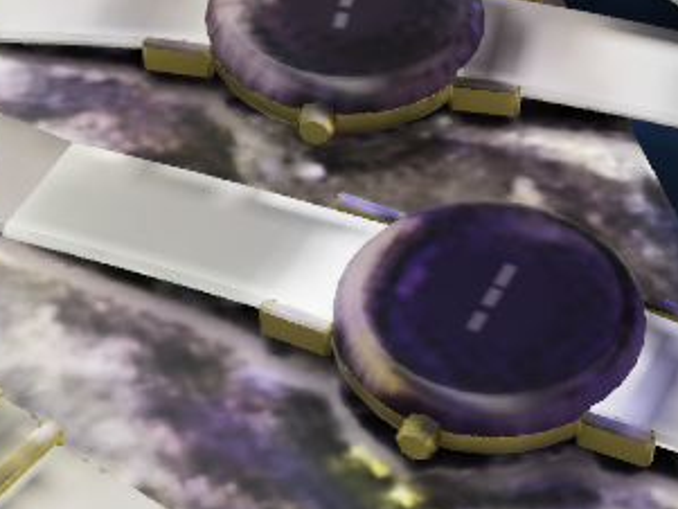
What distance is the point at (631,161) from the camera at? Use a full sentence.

Measured from the camera, the point at (631,161) is 32.1 centimetres away.

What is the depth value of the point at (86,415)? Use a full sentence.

The camera sees the point at (86,415) at a depth of 29.1 centimetres.

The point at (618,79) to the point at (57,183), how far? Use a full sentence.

The point at (57,183) lies at a distance from the point at (618,79) of about 7.1 centimetres.

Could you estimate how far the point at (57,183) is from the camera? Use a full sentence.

In camera coordinates, the point at (57,183) has a depth of 31.5 centimetres.

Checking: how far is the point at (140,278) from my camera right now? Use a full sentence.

The camera sees the point at (140,278) at a depth of 30.6 centimetres.

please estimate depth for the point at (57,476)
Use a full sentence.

In this image, the depth of the point at (57,476) is roughly 28.2 centimetres.

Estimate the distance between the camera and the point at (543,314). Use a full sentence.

Measured from the camera, the point at (543,314) is 28.9 centimetres away.

